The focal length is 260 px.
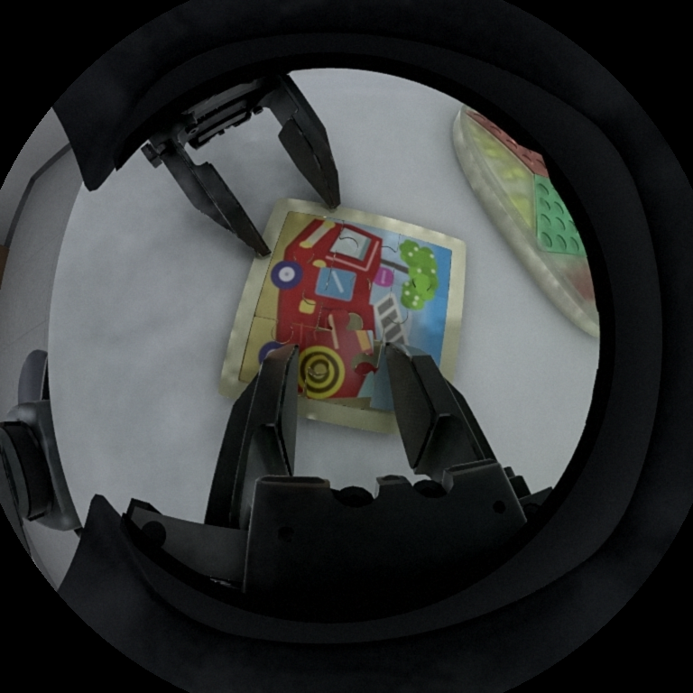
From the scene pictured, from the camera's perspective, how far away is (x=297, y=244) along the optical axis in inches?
4.80

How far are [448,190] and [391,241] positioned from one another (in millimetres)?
66

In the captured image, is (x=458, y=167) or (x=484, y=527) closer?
(x=484, y=527)

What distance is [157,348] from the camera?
11.5 centimetres

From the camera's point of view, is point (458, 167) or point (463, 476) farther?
point (458, 167)

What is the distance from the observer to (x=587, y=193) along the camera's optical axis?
0.029 ft

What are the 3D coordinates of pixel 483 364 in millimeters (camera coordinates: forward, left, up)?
(127, -73, -9)

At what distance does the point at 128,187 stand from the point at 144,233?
2.53 inches

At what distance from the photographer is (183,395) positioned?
0.372 ft

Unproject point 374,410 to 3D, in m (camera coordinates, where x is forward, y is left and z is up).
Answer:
(0.117, -0.013, -0.029)

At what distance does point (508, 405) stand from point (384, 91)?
0.271m

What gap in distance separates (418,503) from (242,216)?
0.372ft

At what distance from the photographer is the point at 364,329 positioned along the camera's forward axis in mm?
119

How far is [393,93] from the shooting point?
15.5 cm

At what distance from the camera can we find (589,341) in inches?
5.41

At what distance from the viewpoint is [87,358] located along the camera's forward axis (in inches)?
4.30
